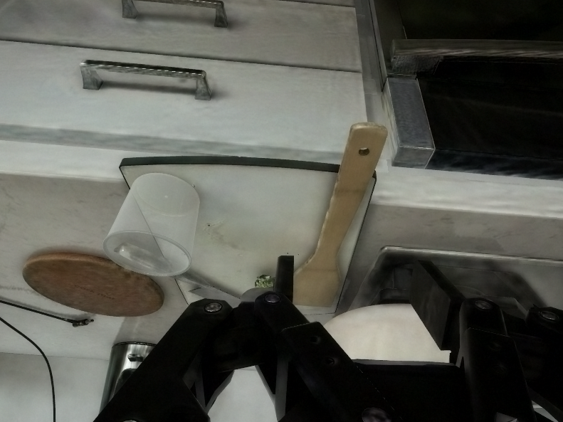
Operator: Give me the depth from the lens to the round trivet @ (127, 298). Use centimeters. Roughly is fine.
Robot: That's 53 centimeters.
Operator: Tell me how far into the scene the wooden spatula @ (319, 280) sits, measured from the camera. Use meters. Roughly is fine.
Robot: It's about 0.44 meters away.
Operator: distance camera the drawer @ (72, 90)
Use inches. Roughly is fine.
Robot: 17 inches or so.
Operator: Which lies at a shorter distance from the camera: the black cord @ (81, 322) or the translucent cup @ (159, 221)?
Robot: The translucent cup sits closer.
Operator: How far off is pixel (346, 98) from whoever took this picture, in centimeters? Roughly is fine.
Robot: Approximately 46 centimeters.
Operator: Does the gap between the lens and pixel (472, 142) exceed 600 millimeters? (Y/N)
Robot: N
